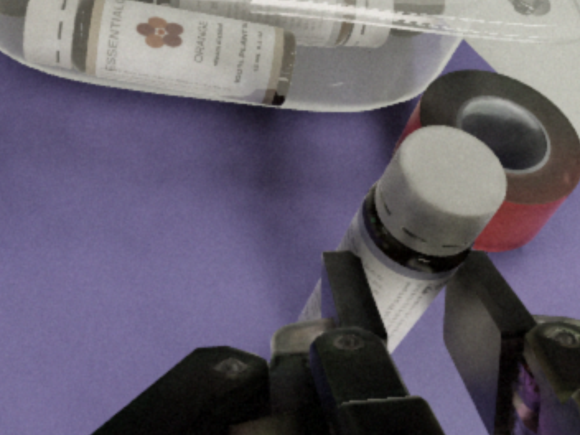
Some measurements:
how far apart the point at (117, 200) and the small white bottle at pixel (417, 256)
Report lengths in cm.
=> 10.3 centimetres
Need depth of the small white bottle at pixel (417, 256) from the camera. Report lengths in cm.
=> 15.7 centimetres
What distance separates the point at (486, 361) from the camera (cm)?
=> 14.7 centimetres
Which has the larger distance to the camera, the point at (368, 154) or the point at (480, 195)?
=> The point at (368, 154)
distance from camera to the point at (394, 381) (cm)?
=> 11.8 centimetres
